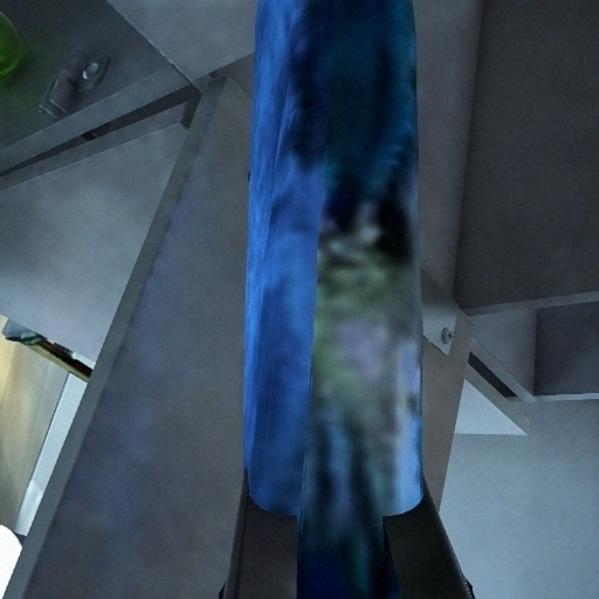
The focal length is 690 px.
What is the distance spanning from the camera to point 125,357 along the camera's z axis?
17.8 centimetres

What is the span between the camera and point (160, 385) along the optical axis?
0.19 m

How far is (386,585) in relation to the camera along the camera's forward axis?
6.8 cm

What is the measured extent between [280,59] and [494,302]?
242 millimetres

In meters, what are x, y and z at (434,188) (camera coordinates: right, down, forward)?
(0.066, -0.054, 0.337)

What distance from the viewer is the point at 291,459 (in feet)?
0.24

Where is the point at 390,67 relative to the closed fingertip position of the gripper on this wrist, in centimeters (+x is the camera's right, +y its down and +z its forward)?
(0.8, -5.9, 0.3)

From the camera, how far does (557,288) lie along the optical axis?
11.94 inches

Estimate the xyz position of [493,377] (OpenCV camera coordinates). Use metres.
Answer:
(0.120, 0.048, 0.428)

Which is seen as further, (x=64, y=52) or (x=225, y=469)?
(x=64, y=52)

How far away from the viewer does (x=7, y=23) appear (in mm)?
312

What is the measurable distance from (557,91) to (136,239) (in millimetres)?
228

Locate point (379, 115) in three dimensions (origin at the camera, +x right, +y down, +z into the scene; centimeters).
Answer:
(1.0, -2.4, 8.9)

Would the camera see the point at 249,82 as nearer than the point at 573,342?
Yes

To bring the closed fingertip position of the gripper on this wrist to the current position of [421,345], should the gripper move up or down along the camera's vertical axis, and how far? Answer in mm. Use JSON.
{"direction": "up", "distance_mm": 24}

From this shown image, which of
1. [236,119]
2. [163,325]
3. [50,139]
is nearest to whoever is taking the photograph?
[163,325]

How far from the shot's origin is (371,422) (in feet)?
0.24

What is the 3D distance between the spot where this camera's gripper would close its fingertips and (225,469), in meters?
0.12

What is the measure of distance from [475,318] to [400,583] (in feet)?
1.01

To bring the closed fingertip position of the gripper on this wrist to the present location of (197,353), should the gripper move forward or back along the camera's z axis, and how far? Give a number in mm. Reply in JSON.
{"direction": "forward", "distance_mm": 109}

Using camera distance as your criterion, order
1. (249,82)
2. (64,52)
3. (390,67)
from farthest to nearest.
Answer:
(64,52), (249,82), (390,67)

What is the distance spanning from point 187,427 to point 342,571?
129 millimetres

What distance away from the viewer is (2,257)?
1.119ft

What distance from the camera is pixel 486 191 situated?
354 mm

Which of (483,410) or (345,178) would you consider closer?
(345,178)

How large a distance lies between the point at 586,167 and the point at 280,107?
26.6 cm

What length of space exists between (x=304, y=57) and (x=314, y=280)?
3.1 cm
